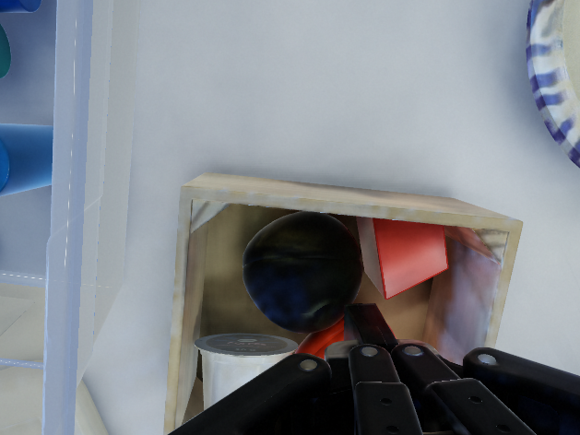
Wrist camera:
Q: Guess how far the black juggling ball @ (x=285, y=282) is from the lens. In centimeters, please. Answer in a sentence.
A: From the viewpoint of this photo, the black juggling ball @ (x=285, y=282) is 17.6 centimetres away.
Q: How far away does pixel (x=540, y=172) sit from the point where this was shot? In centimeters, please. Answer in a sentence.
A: The range from the camera to pixel (x=540, y=172) is 22.7 centimetres.
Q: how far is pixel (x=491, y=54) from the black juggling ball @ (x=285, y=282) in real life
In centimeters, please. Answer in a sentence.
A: A straight line from the black juggling ball @ (x=285, y=282) to pixel (x=491, y=54) would be 15.1 centimetres long.
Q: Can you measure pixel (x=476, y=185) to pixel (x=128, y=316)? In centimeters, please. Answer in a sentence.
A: A string stretched from pixel (x=476, y=185) to pixel (x=128, y=316) would measure 19.9 centimetres.
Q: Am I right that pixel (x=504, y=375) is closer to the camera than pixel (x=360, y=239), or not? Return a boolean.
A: true
